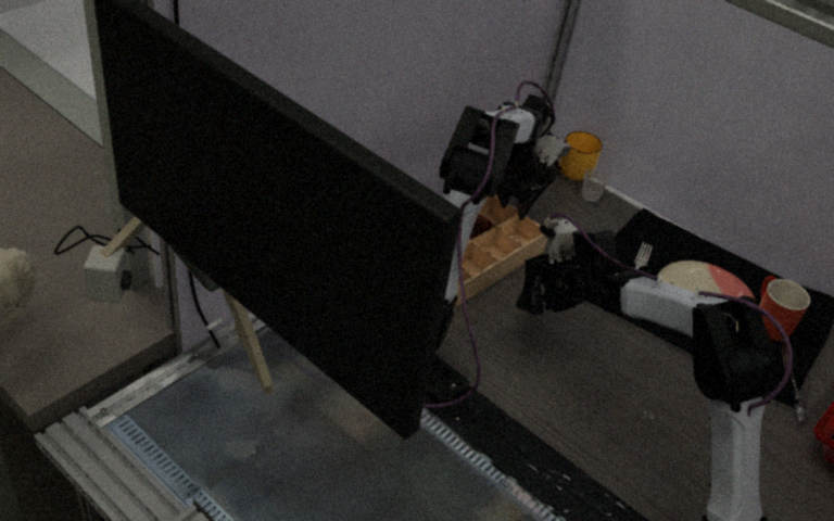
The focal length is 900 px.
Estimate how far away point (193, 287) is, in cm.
152.1
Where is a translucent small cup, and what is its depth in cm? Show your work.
Location: (592, 180)
Opposite edges: (591, 201), (598, 169)
Span in the image = sqrt((598 - 591)**2 + (201 - 169)**2) = 33 px
Real span ~ 7.6 cm
Distance = focal length * real span / span in the image = 900 * 7.6 / 33 = 207.3 cm
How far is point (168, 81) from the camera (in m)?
0.998
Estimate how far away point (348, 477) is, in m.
1.438
